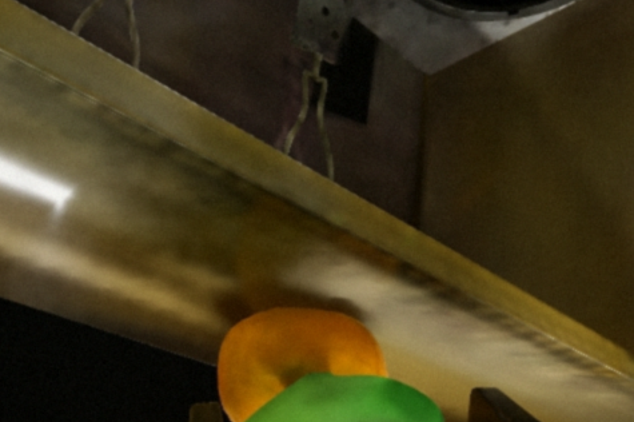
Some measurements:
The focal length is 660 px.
Only counting the approach direction, the hanging utensil seen at <135, 66> is forward of the fingertip plane by 85 millimetres.
Only counting the approach direction, the point at <240, 78> is forward of the fingertip plane by 202 millimetres.
Only counting the approach direction, the point at <280, 4> is forward of the fingertip plane by 240 millimetres.
To line the gripper up with the hanging utensil seen at <135, 66>, it should move 58 millimetres left and 95 millimetres up.
To center on the point at <240, 78>, the arm must translate left.
The gripper's vertical error to the point at <240, 78>, expressed in its own frame, is 101 millimetres up.
Going by the hand-eye camera, the hand must shift toward the point at <280, 4> up.
